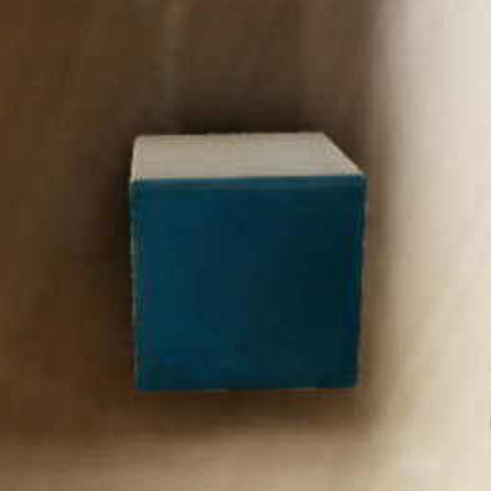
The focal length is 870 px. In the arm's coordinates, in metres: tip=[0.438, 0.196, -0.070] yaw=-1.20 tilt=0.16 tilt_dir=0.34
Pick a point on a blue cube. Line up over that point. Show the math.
Blue cube: pixel (293, 208)
Going straight down, the gripper lands at: (199, 286)
Gap right in the picture ≈ 0.011 m
Gap up in the picture ≈ 0.010 m
Picture right, in the arm's axes = (cos(yaw), sin(yaw)) = (cos(-1.20), sin(-1.20)) = (0.362, -0.932)
Picture up, in the arm's axes = (-sin(yaw), cos(yaw)) = (0.932, 0.362)
Move = gap right × picture right + gap up × picture up = 0.011 × (0.362, -0.932) + 0.010 × (0.932, 0.362) = (0.013, -0.007) m
Target = tip + move = (0.438, 0.196) + (0.013, -0.007) = (0.451, 0.189) m
Distance to move = √(0.013² + (-0.007)²) = 0.015 m
Lined up before moving (within 0.02 m)? 0.015 < 0.02, so yes
